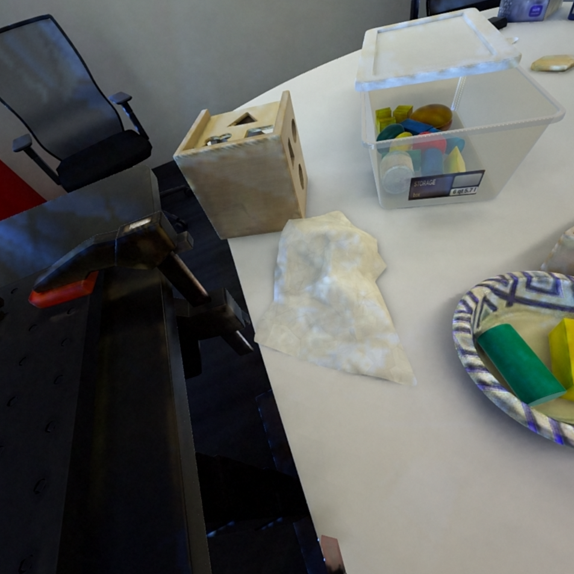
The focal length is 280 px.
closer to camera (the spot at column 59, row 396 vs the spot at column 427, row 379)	the spot at column 59, row 396
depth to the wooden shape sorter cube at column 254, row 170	0.36 m
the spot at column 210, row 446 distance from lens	1.00 m
